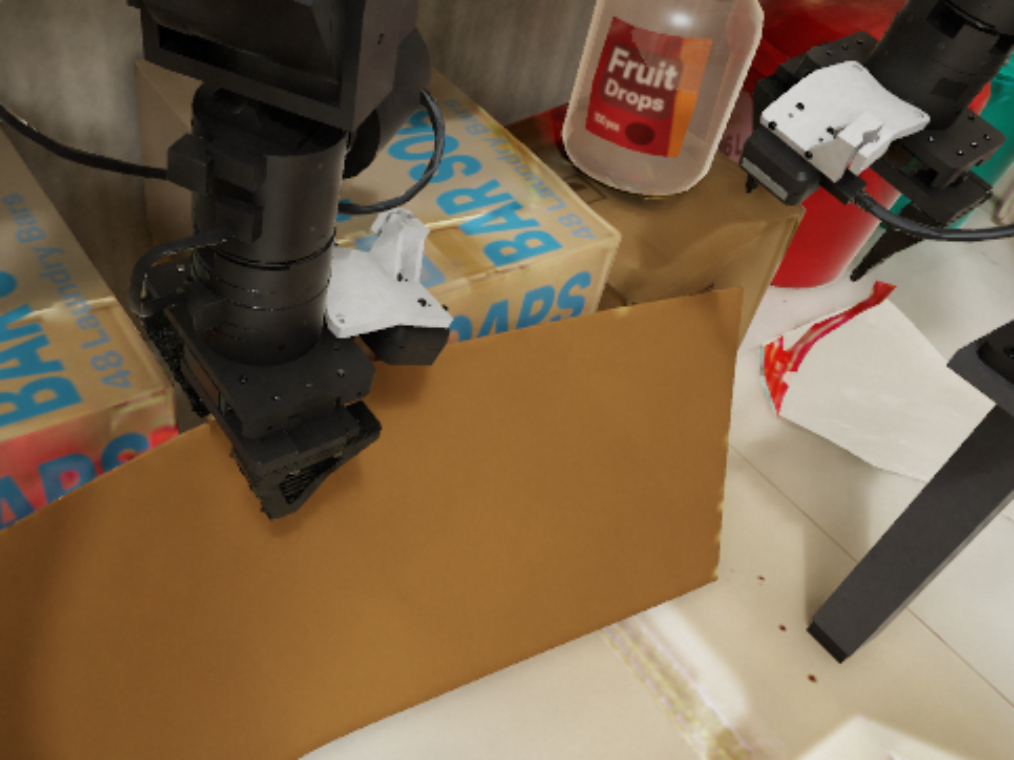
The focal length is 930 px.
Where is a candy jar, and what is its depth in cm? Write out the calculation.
Position in the image: (653, 78)
Edges: (579, 61), (734, 103)
Apparent span = sqrt((734 - 579)^2 + (103 - 61)^2) = 161 px
Actual span: about 13.8 cm
Distance from the camera = focal length * actual span / apparent span = 930 * 13.8 / 161 = 79.7 cm
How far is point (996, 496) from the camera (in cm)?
62.0
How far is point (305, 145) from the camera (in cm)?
33.0
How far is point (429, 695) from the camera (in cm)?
69.8
